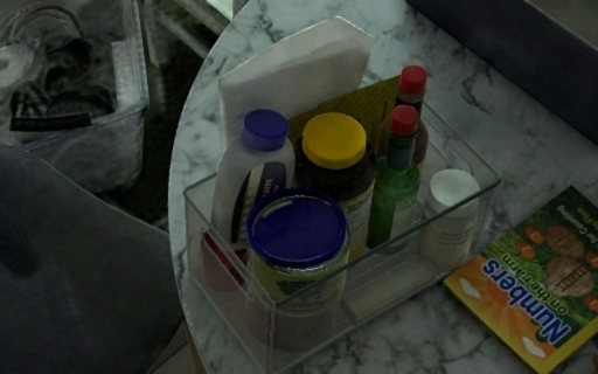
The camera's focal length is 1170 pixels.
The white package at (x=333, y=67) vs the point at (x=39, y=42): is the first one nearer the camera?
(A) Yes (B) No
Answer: (A)
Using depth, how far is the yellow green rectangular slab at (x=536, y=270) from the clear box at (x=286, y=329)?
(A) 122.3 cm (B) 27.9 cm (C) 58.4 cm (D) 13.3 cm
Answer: (B)
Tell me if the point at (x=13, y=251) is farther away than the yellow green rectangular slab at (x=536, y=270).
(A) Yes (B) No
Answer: (A)
